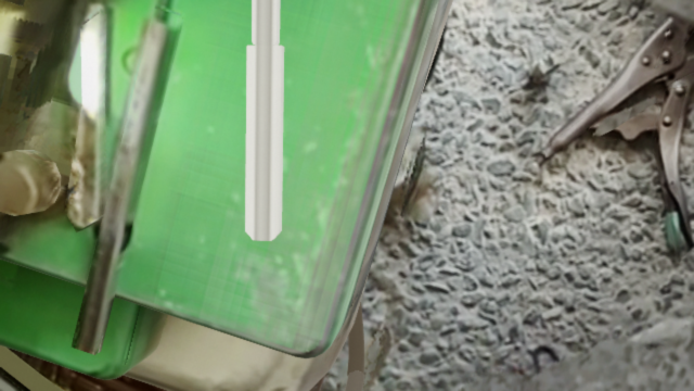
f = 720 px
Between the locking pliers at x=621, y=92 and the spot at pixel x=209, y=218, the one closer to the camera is the spot at pixel x=209, y=218.
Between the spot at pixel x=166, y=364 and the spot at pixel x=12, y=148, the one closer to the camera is the spot at pixel x=12, y=148.
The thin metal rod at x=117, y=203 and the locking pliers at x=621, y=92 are 49.6cm apart.
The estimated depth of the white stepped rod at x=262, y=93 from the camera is 15.4cm.
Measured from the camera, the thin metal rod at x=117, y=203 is 16.1cm away.
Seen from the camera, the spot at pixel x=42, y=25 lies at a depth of 15.3cm.
